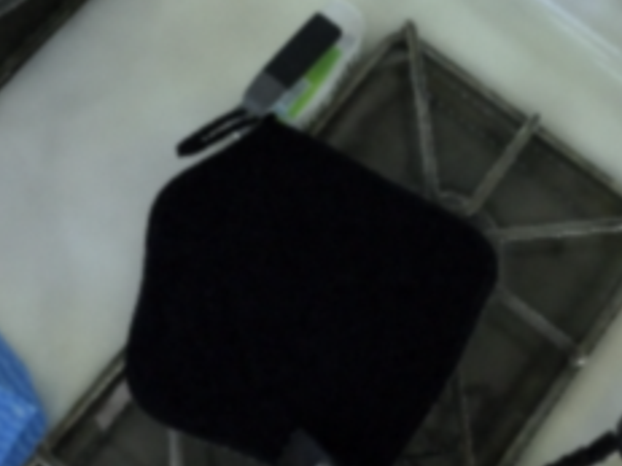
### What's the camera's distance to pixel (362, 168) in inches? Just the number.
17.5

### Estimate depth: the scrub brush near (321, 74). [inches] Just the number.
18.5

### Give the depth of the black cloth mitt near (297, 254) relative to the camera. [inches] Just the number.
15.9

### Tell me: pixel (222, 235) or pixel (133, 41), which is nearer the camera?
pixel (222, 235)

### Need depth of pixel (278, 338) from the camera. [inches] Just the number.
16.0

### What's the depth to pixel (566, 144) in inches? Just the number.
19.2

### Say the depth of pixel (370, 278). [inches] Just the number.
15.9

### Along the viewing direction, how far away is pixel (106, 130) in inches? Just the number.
19.9

